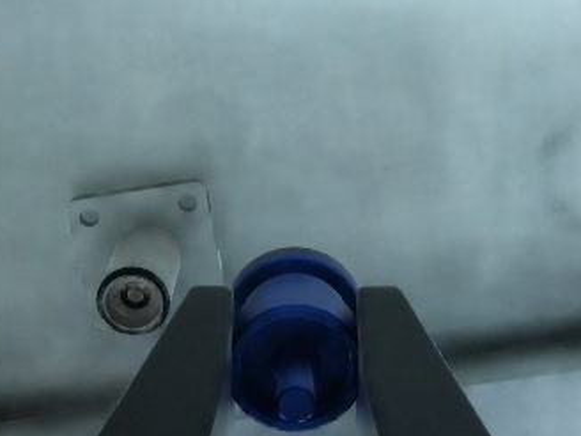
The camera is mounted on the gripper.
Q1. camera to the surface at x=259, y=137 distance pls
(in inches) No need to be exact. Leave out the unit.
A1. 6

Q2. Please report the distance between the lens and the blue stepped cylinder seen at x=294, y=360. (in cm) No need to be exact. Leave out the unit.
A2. 12

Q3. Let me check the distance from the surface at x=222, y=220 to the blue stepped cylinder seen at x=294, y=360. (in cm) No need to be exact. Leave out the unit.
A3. 4

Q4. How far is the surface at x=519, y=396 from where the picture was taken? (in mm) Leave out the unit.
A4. 156

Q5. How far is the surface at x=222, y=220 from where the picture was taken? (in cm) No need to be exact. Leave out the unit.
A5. 16

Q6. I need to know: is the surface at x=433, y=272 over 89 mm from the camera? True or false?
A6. True.

